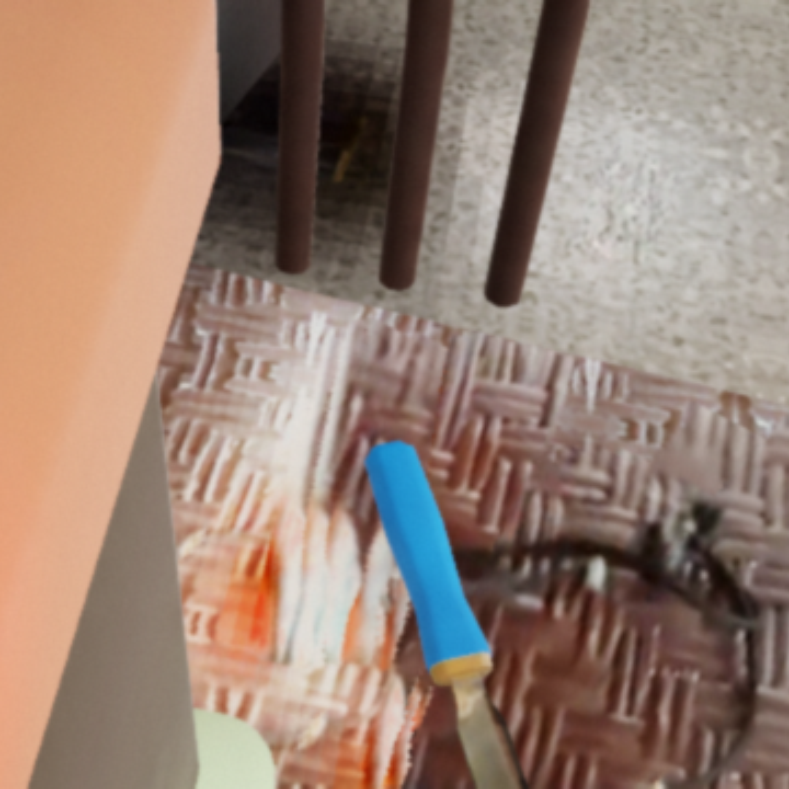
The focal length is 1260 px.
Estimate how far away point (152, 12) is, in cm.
16.5
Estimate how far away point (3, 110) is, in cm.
14.9
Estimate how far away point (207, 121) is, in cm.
18.9
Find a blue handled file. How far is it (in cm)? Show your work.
Pixel: (389, 472)
Edge pixels: (418, 627), (470, 610)
Span in pixels = √((470 - 418)² + (627 - 610)²) = 55 px
Actual span ≈ 2.0 cm
Depth = focal length · actual span / span in pixels = 1260 · 2.0 / 55 = 45.8 cm
